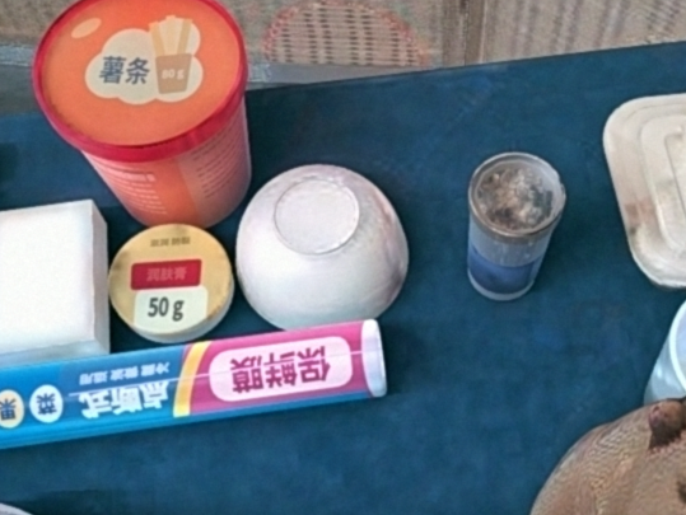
What's the camera's distance to the spot at pixel (69, 223)?
(A) 1044 millimeters
(B) 608 millimeters
(C) 3082 millimeters
(D) 1794 millimeters
B
What is the distance between the spot at pixel (40, 441) and the spot at pixel (69, 223), measured point to point?
(A) 132 millimeters
(B) 236 millimeters
(C) 74 millimeters
A
Give me the depth of the spot at pixel (348, 143).
(A) 141 millimeters
(B) 663 millimeters
(C) 306 millimeters
B
Does the spot at pixel (40, 441) fall at a range of less than 800 millimeters from the camera?
(A) No
(B) Yes
B
How far are the spot at pixel (348, 143) and the spot at pixel (141, 249) from each other?
(A) 154 millimeters
(B) 336 millimeters
A
How far away does the spot at pixel (4, 233) sit from the point where this was shot?
(A) 908 millimeters
(B) 607 millimeters
B
Does the spot at pixel (141, 249) appear deeper in the image than the spot at pixel (331, 26)?
(A) No
(B) Yes
A
